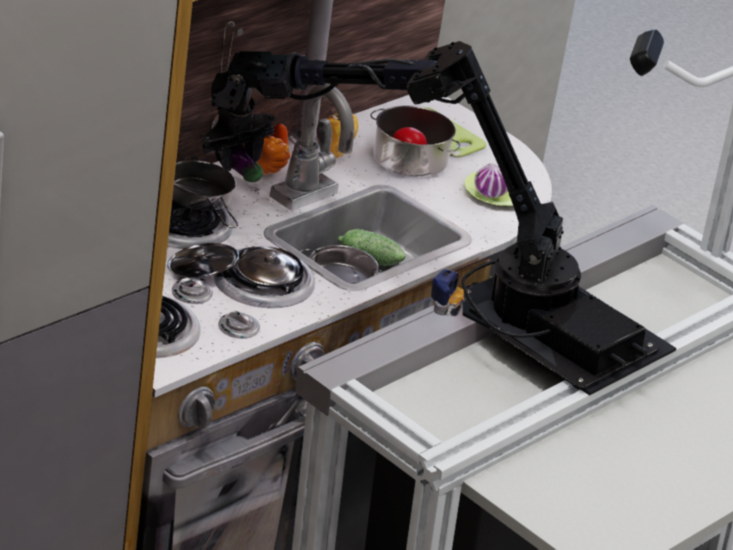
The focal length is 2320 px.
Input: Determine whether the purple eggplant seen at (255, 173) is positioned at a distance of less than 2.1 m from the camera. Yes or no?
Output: no
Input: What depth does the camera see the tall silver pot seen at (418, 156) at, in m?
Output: In camera coordinates, the tall silver pot seen at (418, 156) has a depth of 3.3 m.
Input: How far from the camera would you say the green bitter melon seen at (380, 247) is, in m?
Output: The camera is separated from the green bitter melon seen at (380, 247) by 3.2 m.
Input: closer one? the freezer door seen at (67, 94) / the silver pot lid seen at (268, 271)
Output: In the depth comparison of the freezer door seen at (67, 94) and the silver pot lid seen at (268, 271), the closer one is the freezer door.
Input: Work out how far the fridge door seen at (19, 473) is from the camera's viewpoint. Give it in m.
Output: The camera depth at the fridge door seen at (19, 473) is 2.7 m.
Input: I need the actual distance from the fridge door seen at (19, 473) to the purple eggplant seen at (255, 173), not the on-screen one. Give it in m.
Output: Taking depth into account, the fridge door seen at (19, 473) and the purple eggplant seen at (255, 173) are 0.6 m apart.
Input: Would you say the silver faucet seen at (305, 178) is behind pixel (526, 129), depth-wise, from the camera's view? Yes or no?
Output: no
